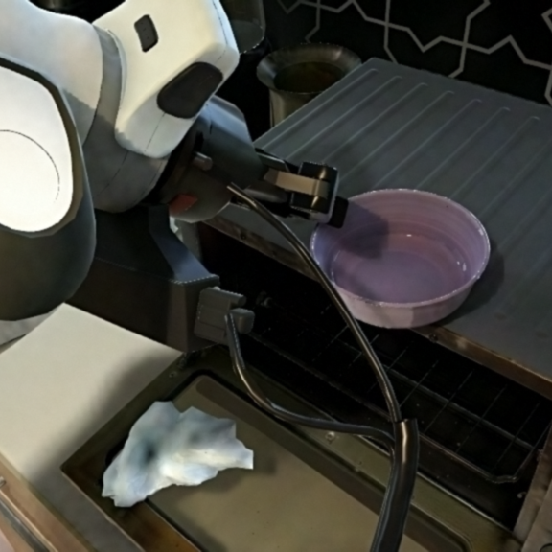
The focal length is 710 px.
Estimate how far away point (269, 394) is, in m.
0.67
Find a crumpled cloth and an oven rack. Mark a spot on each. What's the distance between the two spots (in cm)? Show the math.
Crumpled cloth: pixel (166, 460), depth: about 59.9 cm
Oven rack: pixel (538, 444), depth: about 49.7 cm
Gap across the image: about 27.4 cm
Depth gap = 59.9 - 49.7 = 10.2 cm
Distance = sqrt(gap across the image^2 + depth gap^2) = sqrt(27.4^2 + 10.2^2) = 29.2 cm
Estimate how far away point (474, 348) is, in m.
0.46
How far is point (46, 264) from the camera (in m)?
0.25
